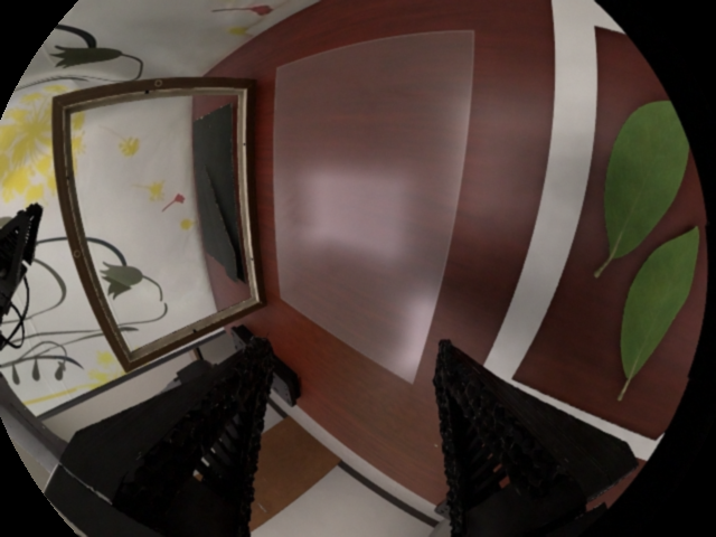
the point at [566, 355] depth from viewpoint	131 mm
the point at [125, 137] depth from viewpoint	329 mm
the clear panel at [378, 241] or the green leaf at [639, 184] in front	The green leaf
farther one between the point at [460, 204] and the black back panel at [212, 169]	The black back panel at [212, 169]
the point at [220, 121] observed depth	322 mm
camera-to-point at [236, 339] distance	484 mm
